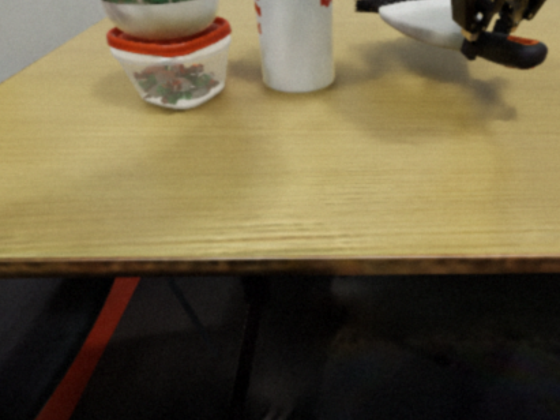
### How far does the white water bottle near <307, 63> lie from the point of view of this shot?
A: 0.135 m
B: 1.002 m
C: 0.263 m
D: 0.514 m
D

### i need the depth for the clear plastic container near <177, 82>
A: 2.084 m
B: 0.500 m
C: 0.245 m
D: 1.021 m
B

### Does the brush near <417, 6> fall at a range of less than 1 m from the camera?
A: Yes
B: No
A

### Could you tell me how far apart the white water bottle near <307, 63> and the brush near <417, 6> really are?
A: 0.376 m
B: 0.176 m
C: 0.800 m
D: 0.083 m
B

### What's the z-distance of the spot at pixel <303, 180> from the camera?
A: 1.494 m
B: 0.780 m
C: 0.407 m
C

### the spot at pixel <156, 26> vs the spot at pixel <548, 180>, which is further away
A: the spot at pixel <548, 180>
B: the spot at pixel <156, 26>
B

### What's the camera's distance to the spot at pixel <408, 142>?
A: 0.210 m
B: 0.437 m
B

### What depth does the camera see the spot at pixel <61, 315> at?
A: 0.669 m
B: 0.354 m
A

